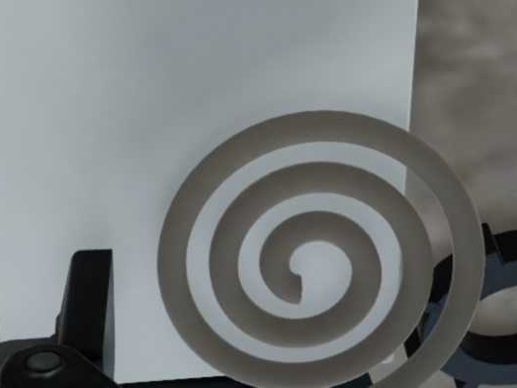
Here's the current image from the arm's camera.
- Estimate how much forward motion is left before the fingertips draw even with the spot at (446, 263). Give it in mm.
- approximately 31 millimetres
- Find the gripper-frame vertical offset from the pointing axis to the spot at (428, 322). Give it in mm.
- 27 millimetres down
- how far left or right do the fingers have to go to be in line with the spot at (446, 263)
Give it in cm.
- 3.6 centimetres right
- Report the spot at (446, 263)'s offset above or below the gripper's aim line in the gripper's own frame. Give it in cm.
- 1.3 centimetres down
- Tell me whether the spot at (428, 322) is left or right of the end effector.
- right
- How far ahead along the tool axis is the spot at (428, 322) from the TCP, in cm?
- approximately 2.8 centimetres
